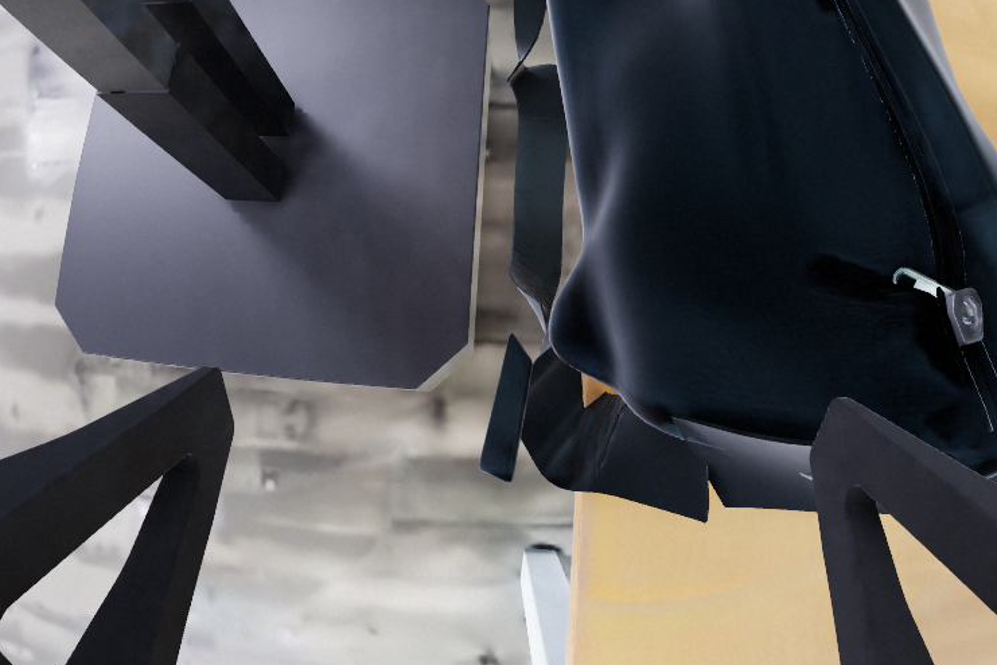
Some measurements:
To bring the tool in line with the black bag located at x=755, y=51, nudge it right.
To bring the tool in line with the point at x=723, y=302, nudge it right.
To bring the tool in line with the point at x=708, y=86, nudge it right.
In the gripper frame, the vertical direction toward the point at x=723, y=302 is down.
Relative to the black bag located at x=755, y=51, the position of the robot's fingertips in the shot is lower.
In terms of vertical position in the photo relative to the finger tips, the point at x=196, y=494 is further down.
